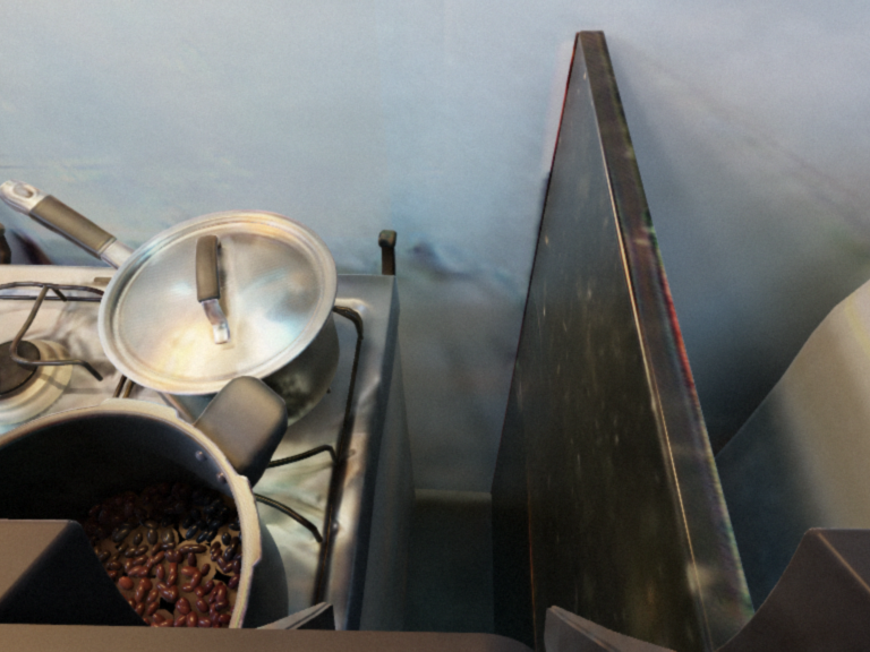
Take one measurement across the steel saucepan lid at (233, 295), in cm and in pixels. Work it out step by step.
Real span ≈ 18.2 cm
Endpoints: (99, 339), (335, 263)
Span in pixels = sqrt((335 - 99)^2 + (339 - 263)^2) = 248 px
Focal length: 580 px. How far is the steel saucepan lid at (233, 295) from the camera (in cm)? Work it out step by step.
Depth = focal length * real span / span in pixels = 580 * 18.2 / 248 = 42.6 cm
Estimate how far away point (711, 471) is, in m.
0.26
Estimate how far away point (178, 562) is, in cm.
41.0
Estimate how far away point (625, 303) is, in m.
0.33
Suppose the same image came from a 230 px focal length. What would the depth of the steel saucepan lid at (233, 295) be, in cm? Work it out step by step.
Depth = focal length * real span / span in pixels = 230 * 18.2 / 248 = 16.9 cm
